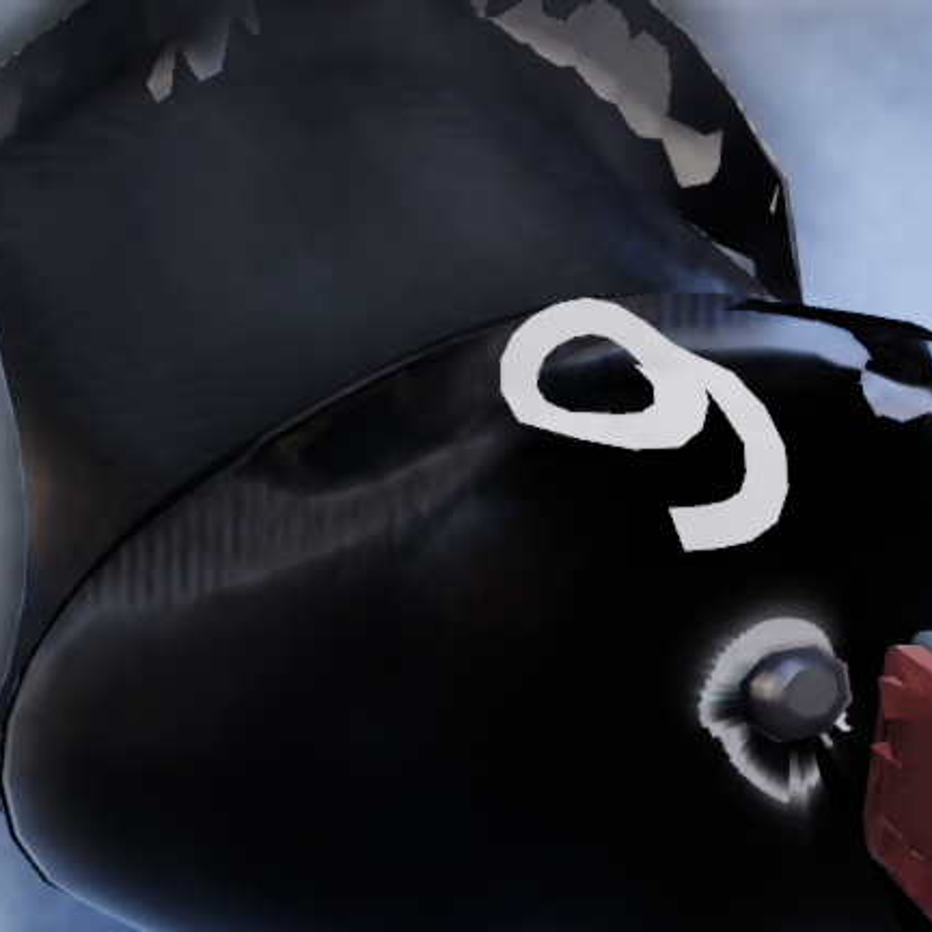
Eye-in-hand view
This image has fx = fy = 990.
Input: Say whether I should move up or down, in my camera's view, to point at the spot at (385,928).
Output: down
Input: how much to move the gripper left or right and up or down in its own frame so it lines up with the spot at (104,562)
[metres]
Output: left by 0.045, then down by 0.024
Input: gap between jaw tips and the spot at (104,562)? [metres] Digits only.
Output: 0.135
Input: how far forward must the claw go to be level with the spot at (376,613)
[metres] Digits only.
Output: 0.055
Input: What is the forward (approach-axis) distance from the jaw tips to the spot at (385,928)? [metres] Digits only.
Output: 0.039
